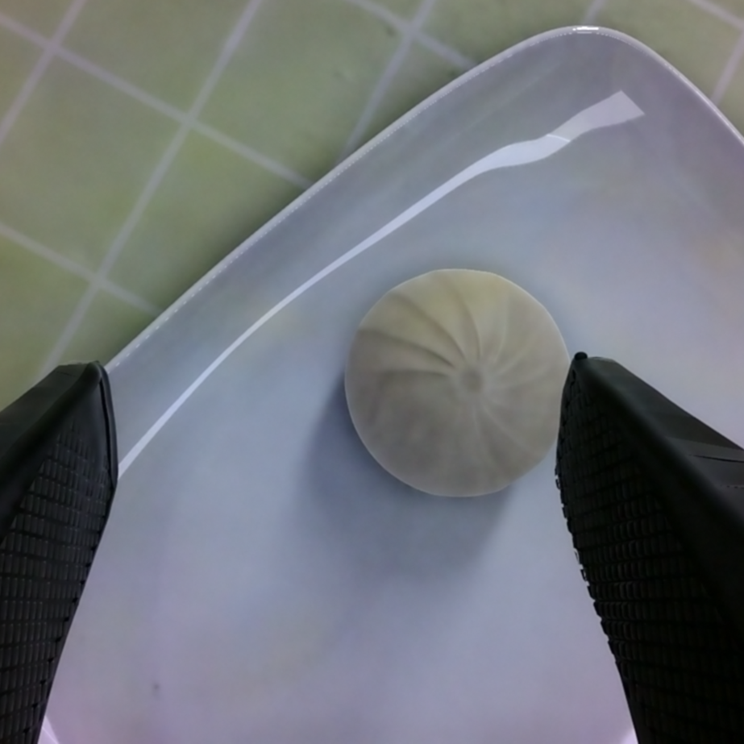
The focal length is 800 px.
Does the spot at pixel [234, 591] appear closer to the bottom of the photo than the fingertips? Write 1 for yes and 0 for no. 1
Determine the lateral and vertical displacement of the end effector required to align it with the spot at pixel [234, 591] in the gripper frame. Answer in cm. Left 2.5cm, down 8.2cm
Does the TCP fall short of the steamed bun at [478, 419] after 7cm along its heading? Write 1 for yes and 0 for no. 0
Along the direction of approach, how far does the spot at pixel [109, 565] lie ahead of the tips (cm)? About 4.5cm
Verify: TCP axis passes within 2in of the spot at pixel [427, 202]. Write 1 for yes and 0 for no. 1
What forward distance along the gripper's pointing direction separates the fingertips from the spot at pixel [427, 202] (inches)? About 3.5in
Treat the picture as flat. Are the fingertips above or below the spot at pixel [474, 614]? Above
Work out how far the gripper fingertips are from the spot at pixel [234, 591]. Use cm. About 9.5cm
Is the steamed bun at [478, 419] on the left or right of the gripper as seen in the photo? Right
